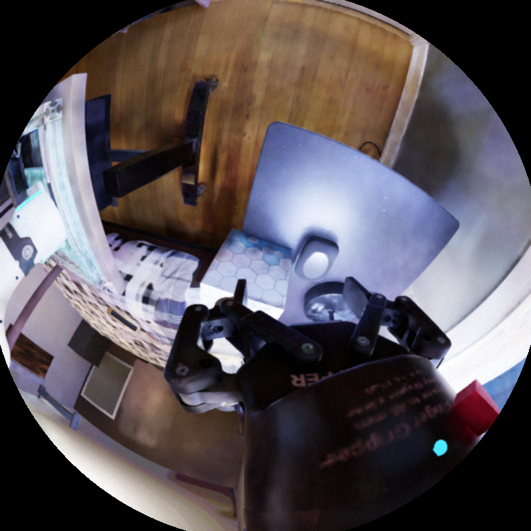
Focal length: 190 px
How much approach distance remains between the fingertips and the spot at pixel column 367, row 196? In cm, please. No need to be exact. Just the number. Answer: 9
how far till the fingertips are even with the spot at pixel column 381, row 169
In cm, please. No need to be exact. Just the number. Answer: 7
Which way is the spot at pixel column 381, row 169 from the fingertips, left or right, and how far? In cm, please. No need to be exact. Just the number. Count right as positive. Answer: +13
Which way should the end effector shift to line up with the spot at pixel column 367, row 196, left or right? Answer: right
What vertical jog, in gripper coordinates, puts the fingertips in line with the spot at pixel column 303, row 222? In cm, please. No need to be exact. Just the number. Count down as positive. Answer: -4
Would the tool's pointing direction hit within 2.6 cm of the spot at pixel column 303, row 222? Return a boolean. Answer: False
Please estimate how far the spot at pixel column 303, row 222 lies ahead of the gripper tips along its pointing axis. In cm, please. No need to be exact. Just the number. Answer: 13
